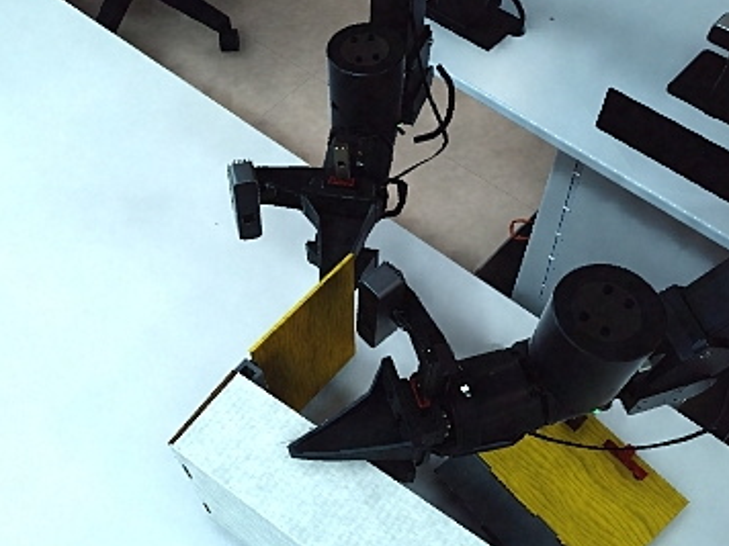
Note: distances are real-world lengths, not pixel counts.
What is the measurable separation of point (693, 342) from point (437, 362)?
16.9 cm

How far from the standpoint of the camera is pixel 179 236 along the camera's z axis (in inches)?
29.47

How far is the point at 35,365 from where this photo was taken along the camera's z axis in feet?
2.192

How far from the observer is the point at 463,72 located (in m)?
0.871

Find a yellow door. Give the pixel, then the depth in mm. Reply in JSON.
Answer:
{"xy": [289, 375], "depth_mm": 573}

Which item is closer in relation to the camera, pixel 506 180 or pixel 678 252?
pixel 678 252

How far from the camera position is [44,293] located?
71.1cm

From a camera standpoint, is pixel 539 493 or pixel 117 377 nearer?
pixel 539 493

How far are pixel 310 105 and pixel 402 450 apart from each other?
1.565 meters

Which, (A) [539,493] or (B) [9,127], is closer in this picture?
(A) [539,493]

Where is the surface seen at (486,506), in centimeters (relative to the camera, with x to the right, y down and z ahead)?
(9.4, 18.2, 57.9)

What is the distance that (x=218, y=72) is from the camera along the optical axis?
1.972 m

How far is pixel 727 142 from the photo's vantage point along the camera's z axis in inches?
31.86

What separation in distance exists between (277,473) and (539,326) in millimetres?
180

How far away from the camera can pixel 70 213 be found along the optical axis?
2.510 ft

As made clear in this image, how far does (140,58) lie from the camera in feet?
2.931

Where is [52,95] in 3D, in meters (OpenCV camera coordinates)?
(-0.362, -0.205, 0.861)

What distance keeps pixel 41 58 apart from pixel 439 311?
57.7 cm
